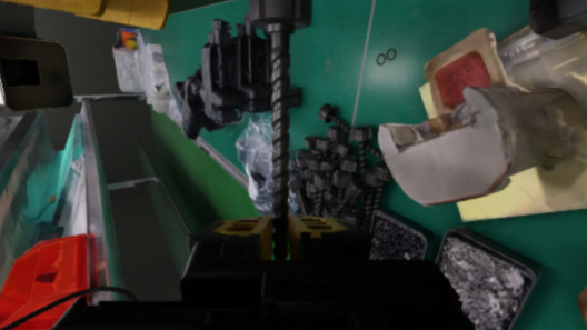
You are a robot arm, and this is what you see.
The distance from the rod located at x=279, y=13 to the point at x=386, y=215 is 0.307 m.
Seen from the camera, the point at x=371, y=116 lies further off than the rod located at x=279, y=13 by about 0.279 m.
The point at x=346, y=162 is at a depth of 0.395 m.
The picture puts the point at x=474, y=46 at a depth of 0.208 m.
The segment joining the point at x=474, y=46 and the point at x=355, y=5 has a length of 0.224 m.
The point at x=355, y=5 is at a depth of 0.389 m.
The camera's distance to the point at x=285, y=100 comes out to 0.131 m.
